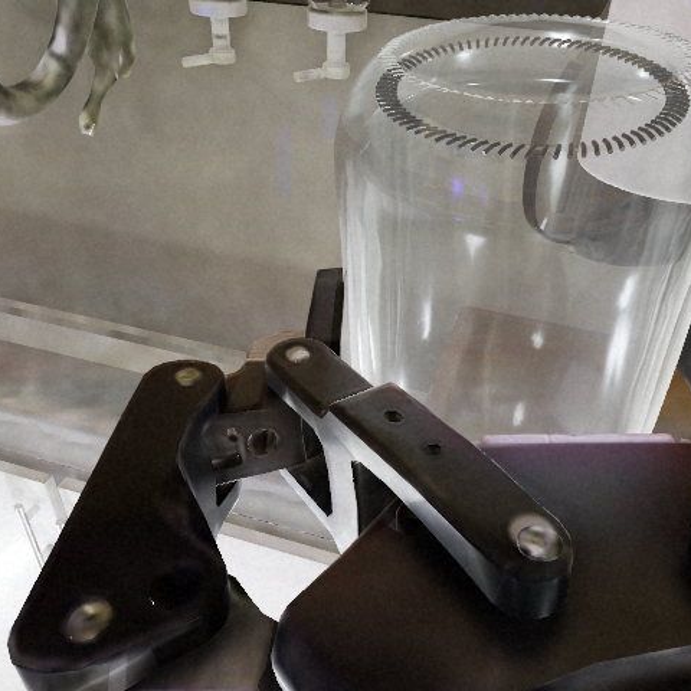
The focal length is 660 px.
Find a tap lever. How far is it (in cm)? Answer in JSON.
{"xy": [104, 77], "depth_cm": 69.0}
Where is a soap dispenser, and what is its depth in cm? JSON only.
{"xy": [219, 9], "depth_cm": 65.7}
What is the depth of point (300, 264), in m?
0.892
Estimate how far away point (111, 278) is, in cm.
100.5
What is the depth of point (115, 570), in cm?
7.9
